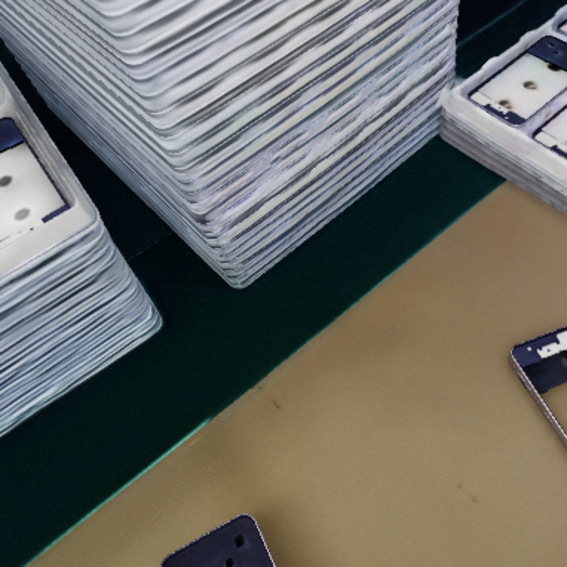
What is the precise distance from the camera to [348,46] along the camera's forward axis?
501 mm

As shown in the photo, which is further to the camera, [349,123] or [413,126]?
[413,126]

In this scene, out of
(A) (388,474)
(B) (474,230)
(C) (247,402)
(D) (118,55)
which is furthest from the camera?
(B) (474,230)

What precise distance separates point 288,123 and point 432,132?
27.1cm

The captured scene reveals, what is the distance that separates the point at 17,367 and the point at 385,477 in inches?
13.24

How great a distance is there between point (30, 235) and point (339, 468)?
322mm

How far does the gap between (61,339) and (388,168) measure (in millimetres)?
415

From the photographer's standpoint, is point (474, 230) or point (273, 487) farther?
point (474, 230)

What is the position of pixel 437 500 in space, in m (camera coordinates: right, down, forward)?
(0.126, 0.176, 0.490)

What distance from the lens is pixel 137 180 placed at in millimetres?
622

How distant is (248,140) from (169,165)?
0.074m

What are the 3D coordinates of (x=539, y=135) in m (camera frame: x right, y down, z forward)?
(0.287, -0.167, 0.622)

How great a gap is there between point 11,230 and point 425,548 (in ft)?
1.367

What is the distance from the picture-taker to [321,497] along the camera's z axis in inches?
19.60

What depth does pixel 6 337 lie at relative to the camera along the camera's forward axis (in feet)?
1.559

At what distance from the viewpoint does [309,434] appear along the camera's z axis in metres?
0.526

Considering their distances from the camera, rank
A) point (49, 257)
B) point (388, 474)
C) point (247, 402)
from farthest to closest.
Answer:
1. point (247, 402)
2. point (388, 474)
3. point (49, 257)

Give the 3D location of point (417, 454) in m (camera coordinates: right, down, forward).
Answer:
(0.115, 0.145, 0.509)

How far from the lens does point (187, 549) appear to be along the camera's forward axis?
16.73 inches

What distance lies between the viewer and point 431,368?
0.548 m

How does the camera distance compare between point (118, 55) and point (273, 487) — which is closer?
point (118, 55)

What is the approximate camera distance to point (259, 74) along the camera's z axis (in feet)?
1.472

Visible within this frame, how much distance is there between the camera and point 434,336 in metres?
0.564
